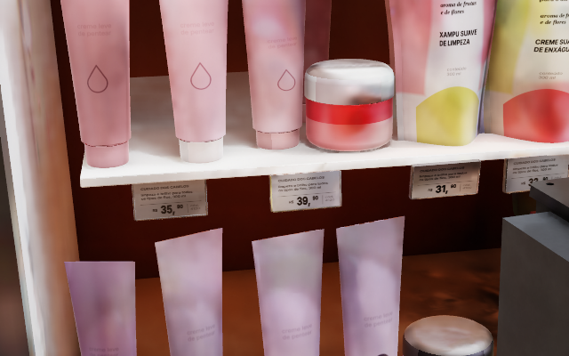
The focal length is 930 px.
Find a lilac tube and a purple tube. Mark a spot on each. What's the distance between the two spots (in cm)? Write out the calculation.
Lilac tube: at (275, 262), depth ≈ 86.2 cm
Purple tube: at (100, 314), depth ≈ 86.4 cm
Offset in the image plane ≈ 16.9 cm
Depth offset = 86.4 − 86.2 = 0.2 cm
Total distance = √(offset in the image plane² + depth offset²) = √(16.9² + 0.2²) = 16.9 cm
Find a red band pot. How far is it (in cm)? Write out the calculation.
Pixel: (361, 115)
Edge pixels: (305, 105), (392, 105)
Size in pixels = 392 − 305 = 87 px
Real size ≈ 8.0 cm
Depth = focal length × real size / size in pixels = 930 × 8.0 / 87 = 85.5 cm
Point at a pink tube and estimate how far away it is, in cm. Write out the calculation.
Pixel: (110, 64)
Edge pixels: (73, 84), (129, 83)
Size in pixels = √((129 − 73)² + (84 − 83)²) = 56 px
Real size ≈ 4.8 cm
Depth = focal length × real size / size in pixels = 930 × 4.8 / 56 = 79.7 cm
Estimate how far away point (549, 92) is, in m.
0.85
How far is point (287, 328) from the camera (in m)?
0.87
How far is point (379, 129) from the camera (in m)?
0.85
